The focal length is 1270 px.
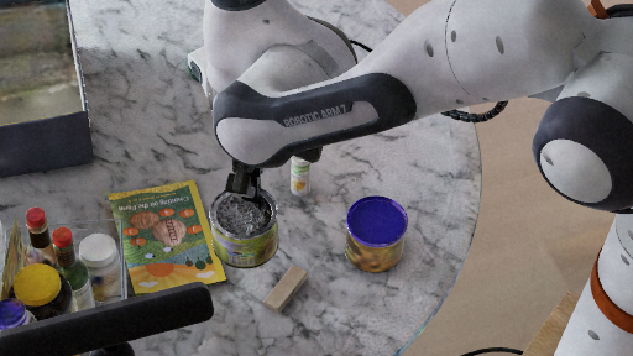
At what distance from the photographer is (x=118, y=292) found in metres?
1.759

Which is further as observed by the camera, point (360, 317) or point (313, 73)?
point (360, 317)

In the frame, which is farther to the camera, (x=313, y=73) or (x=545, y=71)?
(x=313, y=73)

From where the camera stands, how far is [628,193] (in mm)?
1057

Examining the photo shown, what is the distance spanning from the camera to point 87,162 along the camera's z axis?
1.929 m

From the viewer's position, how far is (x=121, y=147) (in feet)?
6.419

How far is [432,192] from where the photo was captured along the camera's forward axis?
75.55 inches

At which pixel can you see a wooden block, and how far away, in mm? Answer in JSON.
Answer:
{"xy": [278, 293], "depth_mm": 1773}

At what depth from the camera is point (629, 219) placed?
1.152 m

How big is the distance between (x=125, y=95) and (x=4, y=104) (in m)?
0.185

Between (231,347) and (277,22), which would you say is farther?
(231,347)

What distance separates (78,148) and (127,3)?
14.53 inches

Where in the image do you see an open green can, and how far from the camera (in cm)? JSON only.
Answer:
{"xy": [246, 225], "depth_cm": 160.7}

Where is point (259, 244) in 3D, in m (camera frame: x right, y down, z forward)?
(-0.071, 0.082, 1.584)

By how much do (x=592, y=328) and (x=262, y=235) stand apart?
1.572 feet

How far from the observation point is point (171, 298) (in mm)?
1033

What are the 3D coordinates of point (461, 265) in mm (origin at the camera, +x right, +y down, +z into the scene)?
(211, 127, 1834)

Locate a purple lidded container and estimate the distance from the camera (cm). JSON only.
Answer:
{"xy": [381, 225], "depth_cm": 179.0}

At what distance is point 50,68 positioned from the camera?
6.741 ft

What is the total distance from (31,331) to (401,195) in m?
0.967
